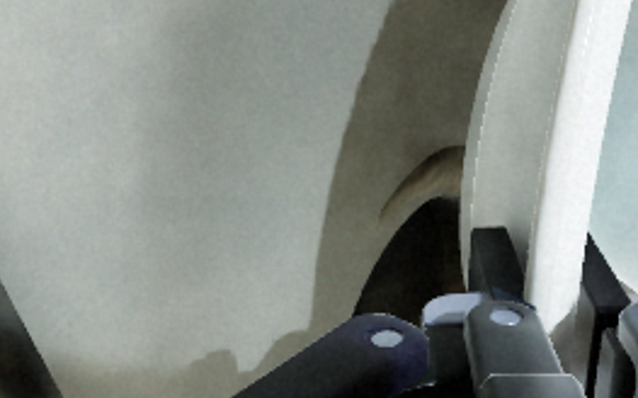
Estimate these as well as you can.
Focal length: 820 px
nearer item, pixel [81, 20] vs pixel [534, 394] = Pixel [534, 394].
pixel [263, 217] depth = 172 mm.
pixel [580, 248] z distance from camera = 137 mm.
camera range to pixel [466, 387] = 120 mm.
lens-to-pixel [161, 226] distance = 150 mm.
